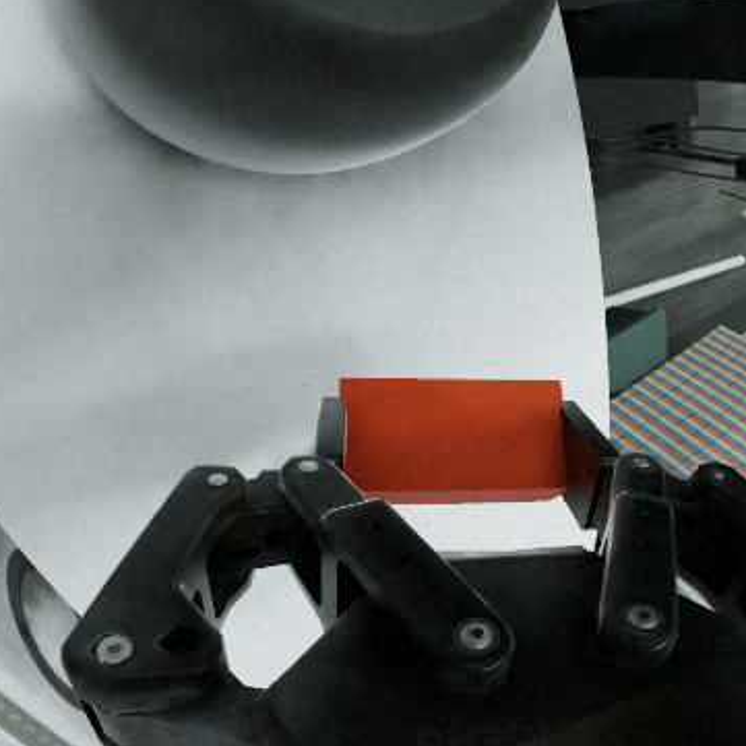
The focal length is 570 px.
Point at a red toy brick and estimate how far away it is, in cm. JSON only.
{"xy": [399, 457], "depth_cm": 14.9}
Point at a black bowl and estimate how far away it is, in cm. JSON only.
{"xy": [294, 77], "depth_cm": 11.9}
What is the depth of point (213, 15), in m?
0.104
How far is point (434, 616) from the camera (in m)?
0.073
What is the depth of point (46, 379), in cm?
18.2
